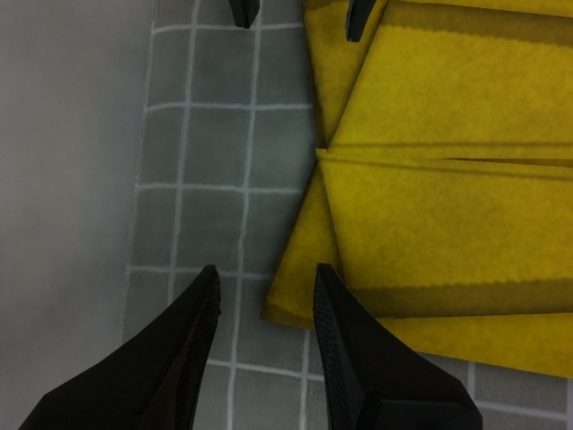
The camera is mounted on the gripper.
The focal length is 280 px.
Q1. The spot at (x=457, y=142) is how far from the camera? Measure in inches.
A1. 4.9 in

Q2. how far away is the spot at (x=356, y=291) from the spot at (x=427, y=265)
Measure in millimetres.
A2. 33 mm

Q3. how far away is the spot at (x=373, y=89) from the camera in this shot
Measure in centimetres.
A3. 13.2 cm

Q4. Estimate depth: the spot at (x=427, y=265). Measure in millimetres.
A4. 123 mm

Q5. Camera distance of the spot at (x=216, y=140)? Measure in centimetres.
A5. 15.8 cm

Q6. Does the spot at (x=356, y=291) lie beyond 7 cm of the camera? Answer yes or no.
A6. yes

